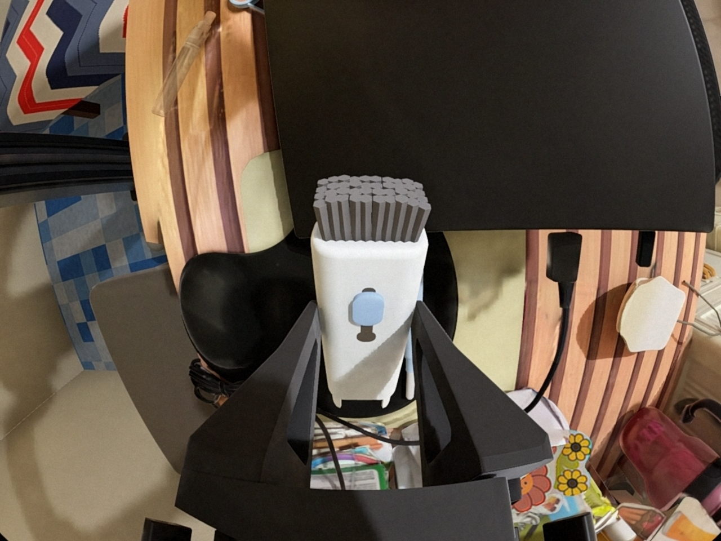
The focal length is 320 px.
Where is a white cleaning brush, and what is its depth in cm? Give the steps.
Position in the image: (368, 307)
Endpoints: (315, 288), (417, 296)
Size in the image = √((417 − 315)² + (296 − 288)²) = 102 px
True size ≈ 3.6 cm
Depth = focal length × true size ÷ size in the image = 320 × 3.6 ÷ 102 = 11.3 cm
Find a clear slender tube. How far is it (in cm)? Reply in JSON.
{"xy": [164, 97], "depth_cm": 17.1}
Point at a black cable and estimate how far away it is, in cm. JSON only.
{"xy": [568, 268], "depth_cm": 12.3}
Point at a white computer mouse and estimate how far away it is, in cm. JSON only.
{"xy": [639, 327], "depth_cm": 18.4}
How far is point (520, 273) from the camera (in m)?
0.212
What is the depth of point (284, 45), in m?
0.149
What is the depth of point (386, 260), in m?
0.096
